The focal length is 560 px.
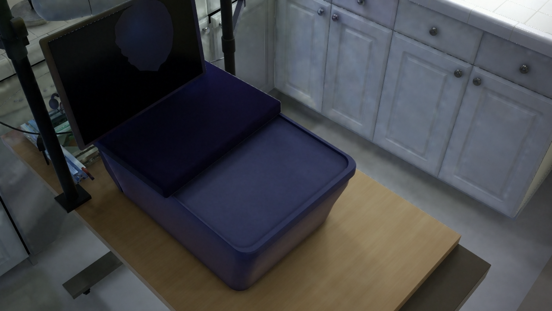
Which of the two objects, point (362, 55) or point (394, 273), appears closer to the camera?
point (394, 273)

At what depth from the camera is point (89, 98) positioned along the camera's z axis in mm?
1159

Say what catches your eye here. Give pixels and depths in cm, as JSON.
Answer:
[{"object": "laptop", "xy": [111, 65], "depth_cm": 117.0}, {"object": "base cabinet door", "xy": [296, 49], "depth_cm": 264.8}]

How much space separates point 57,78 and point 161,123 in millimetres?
262

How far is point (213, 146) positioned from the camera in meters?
1.22

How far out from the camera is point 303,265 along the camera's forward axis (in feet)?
4.21

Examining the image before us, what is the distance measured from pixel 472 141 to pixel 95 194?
59.03 inches

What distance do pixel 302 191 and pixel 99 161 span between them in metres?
0.63

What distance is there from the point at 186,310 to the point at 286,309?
0.21 meters

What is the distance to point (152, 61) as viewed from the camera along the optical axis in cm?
124.9

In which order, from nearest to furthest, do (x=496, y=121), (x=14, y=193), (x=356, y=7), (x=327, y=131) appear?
(x=14, y=193) → (x=496, y=121) → (x=356, y=7) → (x=327, y=131)

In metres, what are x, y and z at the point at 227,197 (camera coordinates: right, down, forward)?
(-0.102, 0.089, 1.175)

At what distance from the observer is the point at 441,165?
242.9 cm

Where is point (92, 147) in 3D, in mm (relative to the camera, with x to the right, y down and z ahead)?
(-499, -20, 1512)

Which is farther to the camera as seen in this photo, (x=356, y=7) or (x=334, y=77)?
(x=334, y=77)

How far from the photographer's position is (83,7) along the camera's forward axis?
1378 mm

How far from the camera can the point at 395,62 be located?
7.498ft

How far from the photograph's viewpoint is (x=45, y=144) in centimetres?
126.7
